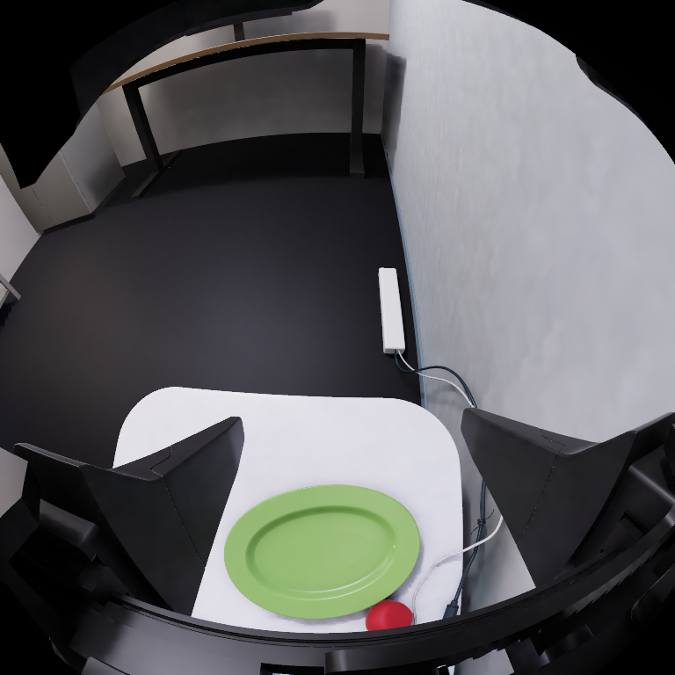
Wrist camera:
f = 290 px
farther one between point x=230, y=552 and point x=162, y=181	point x=162, y=181
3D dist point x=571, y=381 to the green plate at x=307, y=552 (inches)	13.1
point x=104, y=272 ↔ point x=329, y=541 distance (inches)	54.4
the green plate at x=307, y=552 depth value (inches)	10.8
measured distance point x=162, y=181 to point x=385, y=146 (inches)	55.0
